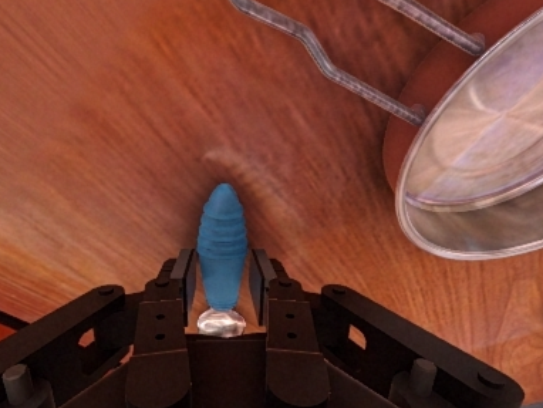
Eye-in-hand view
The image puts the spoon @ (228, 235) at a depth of 13.4 centimeters.
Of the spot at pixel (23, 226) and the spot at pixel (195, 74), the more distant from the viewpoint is the spot at pixel (23, 226).
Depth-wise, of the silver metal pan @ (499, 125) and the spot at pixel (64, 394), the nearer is the spot at pixel (64, 394).
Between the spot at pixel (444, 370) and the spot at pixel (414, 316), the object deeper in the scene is the spot at pixel (414, 316).
